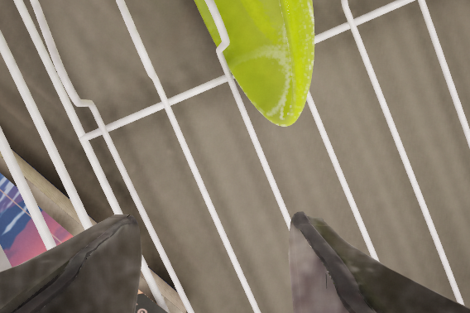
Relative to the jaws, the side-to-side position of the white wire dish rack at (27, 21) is 8.9 cm to the left.
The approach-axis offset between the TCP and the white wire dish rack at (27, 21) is 14.9 cm.
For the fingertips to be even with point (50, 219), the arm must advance 9.3 cm.
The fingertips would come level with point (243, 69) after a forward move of 13.0 cm.
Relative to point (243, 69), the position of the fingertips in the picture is lower.
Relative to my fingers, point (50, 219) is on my left.
